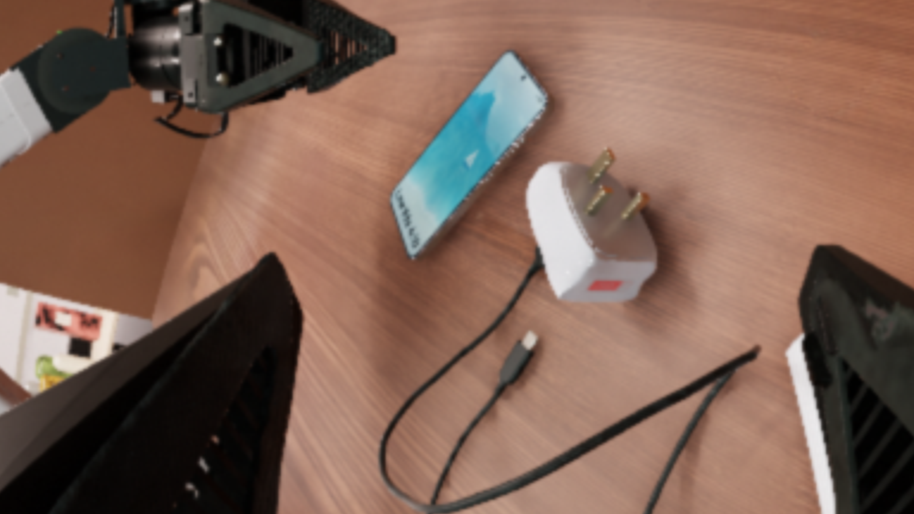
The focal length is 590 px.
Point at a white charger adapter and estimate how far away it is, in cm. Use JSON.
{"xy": [593, 208], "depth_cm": 25.6}
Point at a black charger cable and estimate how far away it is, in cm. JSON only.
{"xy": [496, 491], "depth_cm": 15.7}
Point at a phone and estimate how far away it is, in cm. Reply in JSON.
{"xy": [498, 96], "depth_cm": 37.9}
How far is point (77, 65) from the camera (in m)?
0.305
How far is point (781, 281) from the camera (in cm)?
23.2
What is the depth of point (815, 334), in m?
0.089
